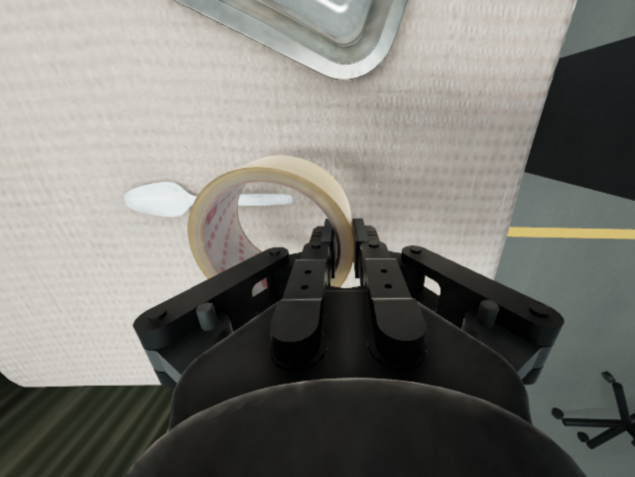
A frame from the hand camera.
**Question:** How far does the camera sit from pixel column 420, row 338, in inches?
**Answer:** 2.1

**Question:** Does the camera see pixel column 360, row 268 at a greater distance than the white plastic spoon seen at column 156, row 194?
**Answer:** No.

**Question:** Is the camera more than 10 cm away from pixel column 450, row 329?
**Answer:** No.

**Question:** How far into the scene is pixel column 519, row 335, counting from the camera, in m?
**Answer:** 0.068

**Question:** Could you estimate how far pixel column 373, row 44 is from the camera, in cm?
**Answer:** 16.2

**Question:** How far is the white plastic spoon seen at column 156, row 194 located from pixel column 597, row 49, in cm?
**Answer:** 47.2

